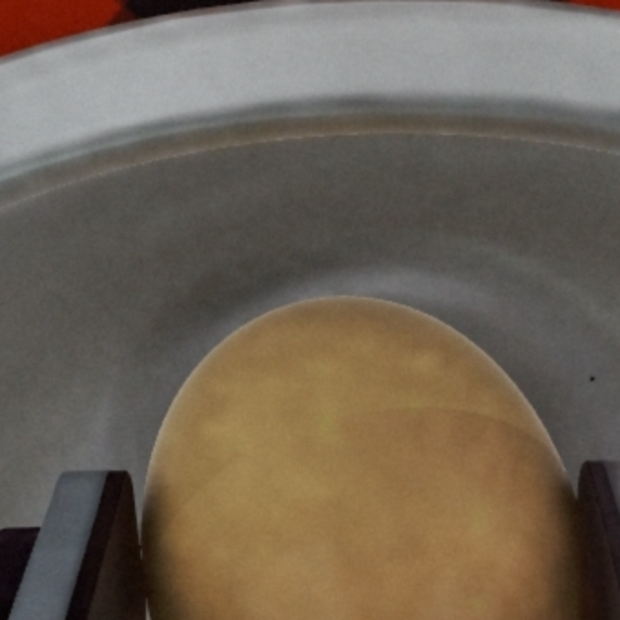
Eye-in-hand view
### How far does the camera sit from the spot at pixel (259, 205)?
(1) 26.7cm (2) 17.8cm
(2) 17.8cm

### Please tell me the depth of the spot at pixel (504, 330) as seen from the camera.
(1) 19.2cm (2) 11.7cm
(1) 19.2cm

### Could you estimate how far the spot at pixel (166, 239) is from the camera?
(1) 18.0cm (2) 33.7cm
(1) 18.0cm

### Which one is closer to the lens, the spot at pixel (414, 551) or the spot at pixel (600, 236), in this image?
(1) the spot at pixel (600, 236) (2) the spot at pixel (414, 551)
(2) the spot at pixel (414, 551)

